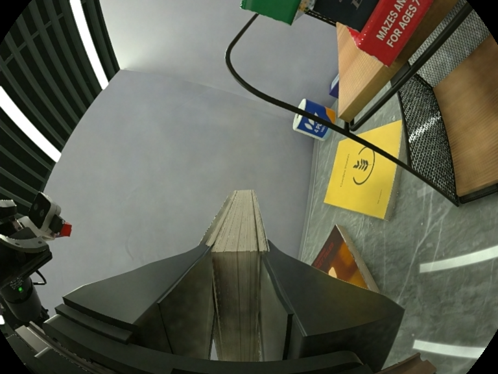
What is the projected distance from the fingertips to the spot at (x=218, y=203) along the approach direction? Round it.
Roughly 43 centimeters

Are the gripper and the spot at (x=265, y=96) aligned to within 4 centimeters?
No

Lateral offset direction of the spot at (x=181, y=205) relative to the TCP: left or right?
Left

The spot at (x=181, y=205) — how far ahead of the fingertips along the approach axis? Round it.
Roughly 41 centimeters

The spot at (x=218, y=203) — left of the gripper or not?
Yes

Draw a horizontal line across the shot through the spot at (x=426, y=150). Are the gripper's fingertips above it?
No

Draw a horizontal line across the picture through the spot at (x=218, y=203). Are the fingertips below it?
Yes

